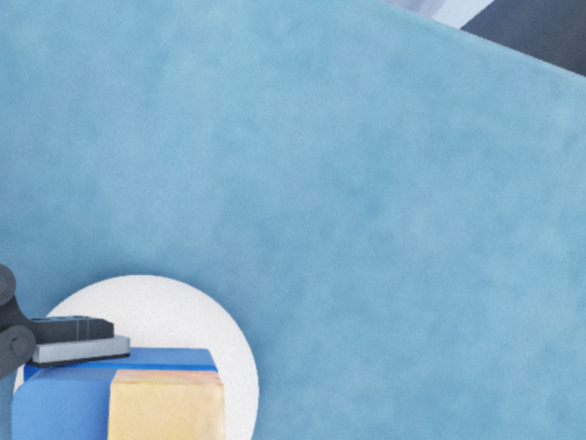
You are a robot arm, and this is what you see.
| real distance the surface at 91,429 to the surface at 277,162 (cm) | 16.2 |
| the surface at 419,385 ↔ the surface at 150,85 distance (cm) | 18.9 |
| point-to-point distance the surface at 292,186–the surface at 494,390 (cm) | 13.7 |
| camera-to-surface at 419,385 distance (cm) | 28.3 |
